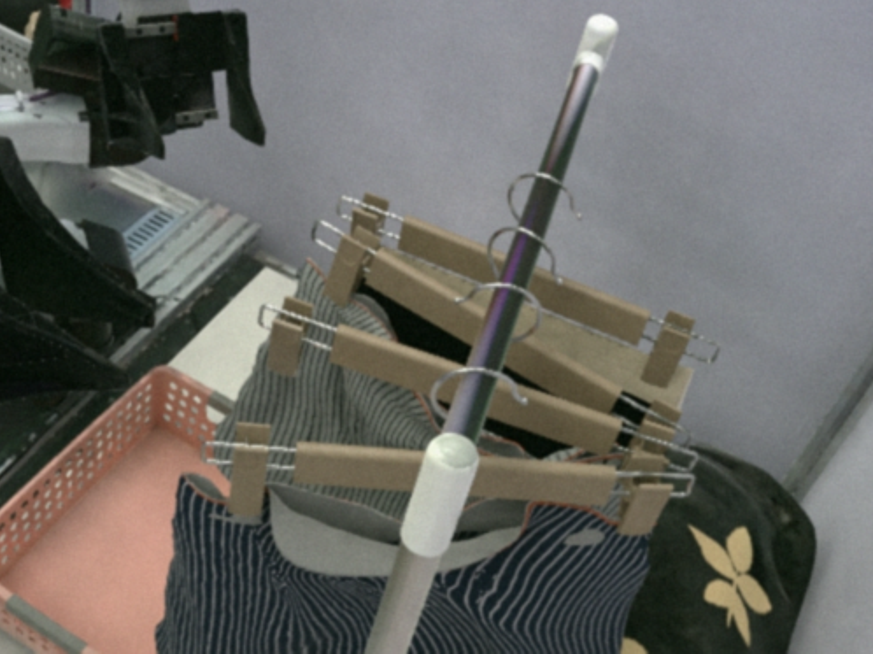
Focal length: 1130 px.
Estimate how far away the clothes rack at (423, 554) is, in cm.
54.3
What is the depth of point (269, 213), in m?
1.490
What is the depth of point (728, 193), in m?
1.153
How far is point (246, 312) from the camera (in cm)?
137.4
